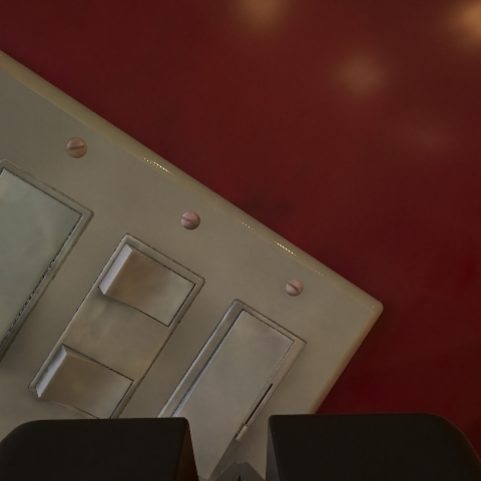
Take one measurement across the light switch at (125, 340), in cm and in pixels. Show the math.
Physical span ~ 3.3 cm
Endpoints: (77, 309), (155, 359)
Apparent span = sqrt((155 - 77)**2 + (359 - 309)**2) = 93 px
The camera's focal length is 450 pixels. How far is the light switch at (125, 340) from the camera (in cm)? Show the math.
Depth = focal length * physical span / apparent span = 450 * 3.3 / 93 = 16.0 cm
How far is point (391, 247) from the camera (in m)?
0.185
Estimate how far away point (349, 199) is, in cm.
17.9
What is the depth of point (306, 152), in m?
0.174
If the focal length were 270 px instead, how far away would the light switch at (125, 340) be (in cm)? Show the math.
Depth = focal length * physical span / apparent span = 270 * 3.3 / 93 = 9.6 cm
